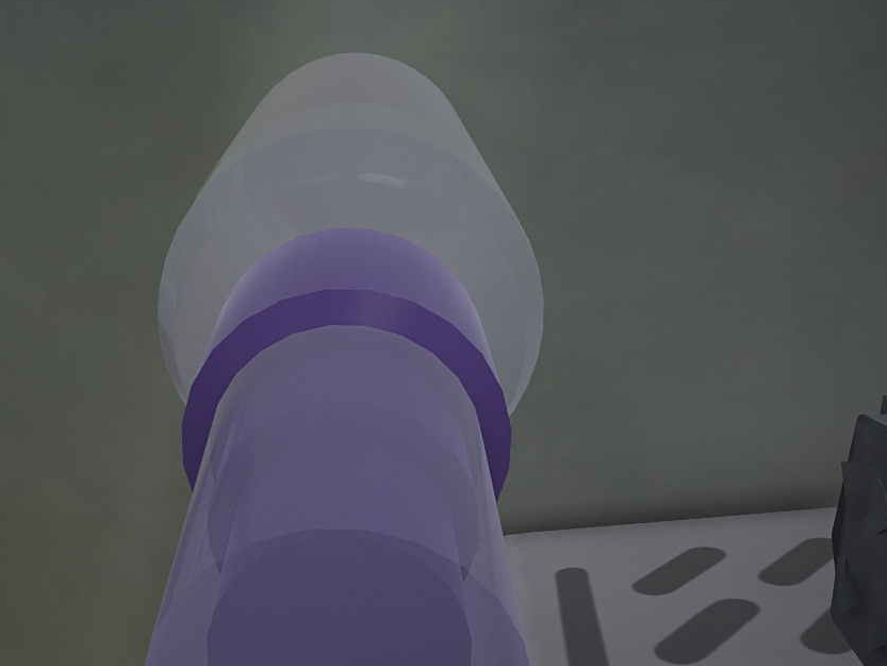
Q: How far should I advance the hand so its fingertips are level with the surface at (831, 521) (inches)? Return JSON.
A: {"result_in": 4.6}
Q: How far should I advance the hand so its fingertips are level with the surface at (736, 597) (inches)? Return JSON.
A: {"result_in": 3.6}
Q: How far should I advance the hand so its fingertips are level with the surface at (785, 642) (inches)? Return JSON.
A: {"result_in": 3.0}
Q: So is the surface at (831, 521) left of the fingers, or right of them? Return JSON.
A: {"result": "right"}
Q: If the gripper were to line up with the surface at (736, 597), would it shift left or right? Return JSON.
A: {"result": "right"}
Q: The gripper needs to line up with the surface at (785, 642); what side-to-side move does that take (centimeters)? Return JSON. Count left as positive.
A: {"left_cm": -6.3}
